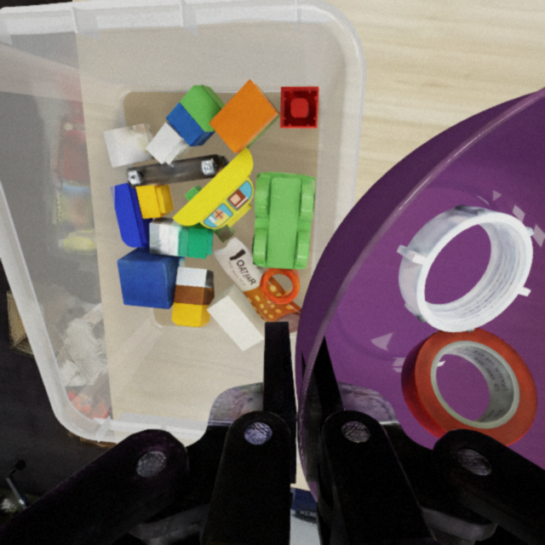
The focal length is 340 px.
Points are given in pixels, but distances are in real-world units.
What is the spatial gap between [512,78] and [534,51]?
2.2 centimetres

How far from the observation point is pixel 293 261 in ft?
1.126

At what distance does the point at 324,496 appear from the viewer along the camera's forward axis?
66 millimetres

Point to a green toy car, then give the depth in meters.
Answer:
[278, 209], 0.321 meters

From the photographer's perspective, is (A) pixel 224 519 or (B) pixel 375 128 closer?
(A) pixel 224 519

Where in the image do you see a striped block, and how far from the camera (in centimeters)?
[195, 301], 35.6 centimeters

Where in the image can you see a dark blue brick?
[124,209]

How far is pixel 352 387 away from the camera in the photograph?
0.080 meters

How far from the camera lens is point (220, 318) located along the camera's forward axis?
368 mm

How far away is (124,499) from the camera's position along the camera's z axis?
0.164ft

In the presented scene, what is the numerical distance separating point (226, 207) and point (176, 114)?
9.0 centimetres

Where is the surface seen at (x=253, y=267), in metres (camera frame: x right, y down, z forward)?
(-0.021, -0.005, 0.364)

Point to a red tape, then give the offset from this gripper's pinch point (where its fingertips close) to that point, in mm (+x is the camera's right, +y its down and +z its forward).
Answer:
(485,354), offset (90, 13, 44)

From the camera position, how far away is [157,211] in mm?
338

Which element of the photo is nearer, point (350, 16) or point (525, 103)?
point (525, 103)

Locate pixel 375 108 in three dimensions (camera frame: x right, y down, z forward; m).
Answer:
(0.092, -0.148, 0.303)

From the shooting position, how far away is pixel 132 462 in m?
0.056

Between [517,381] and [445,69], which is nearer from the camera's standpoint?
[517,381]

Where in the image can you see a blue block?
(141, 284)

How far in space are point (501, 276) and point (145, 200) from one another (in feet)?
0.994

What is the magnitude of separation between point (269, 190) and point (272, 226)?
0.112 feet

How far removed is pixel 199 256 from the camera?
352mm
